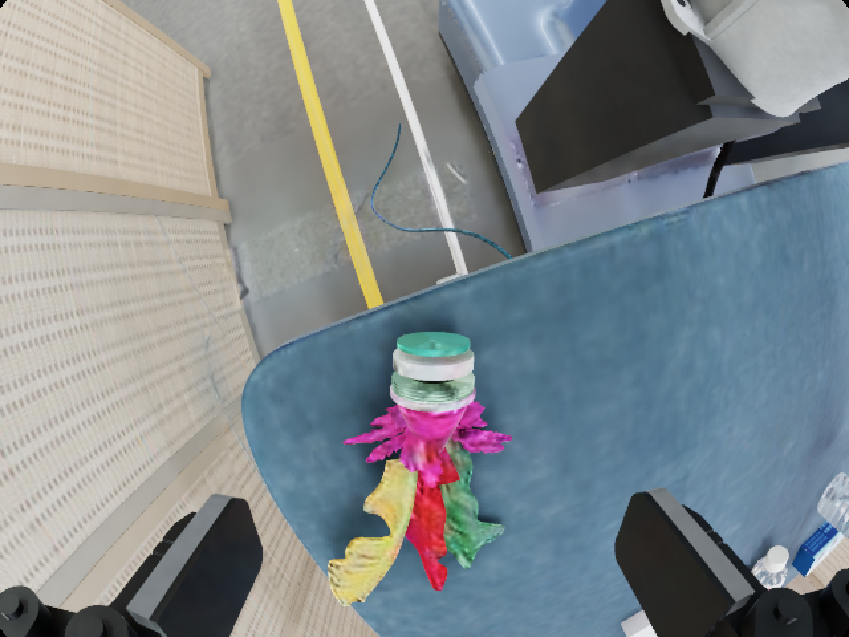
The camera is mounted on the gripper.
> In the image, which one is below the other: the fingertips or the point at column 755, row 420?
In the image, the fingertips are below the point at column 755, row 420.
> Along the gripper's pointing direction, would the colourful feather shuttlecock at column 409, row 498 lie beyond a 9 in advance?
No
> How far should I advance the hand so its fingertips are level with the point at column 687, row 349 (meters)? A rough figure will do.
Roughly 0.12 m.
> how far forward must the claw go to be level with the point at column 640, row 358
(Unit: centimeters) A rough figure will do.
Around 12 cm to go.
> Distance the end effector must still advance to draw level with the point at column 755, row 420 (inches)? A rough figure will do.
Roughly 5 in ahead of the tips.
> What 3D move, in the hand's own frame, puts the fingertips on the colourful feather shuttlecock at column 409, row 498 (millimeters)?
Move the gripper 12 mm to the left, 71 mm down and 95 mm forward.
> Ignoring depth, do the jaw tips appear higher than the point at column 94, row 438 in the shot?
No.
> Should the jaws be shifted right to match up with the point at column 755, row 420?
Yes
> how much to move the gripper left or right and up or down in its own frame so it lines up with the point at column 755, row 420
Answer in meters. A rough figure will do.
The in-plane displacement from the gripper axis to the point at column 755, row 420 amounts to 0.28 m to the right and 0.06 m down.
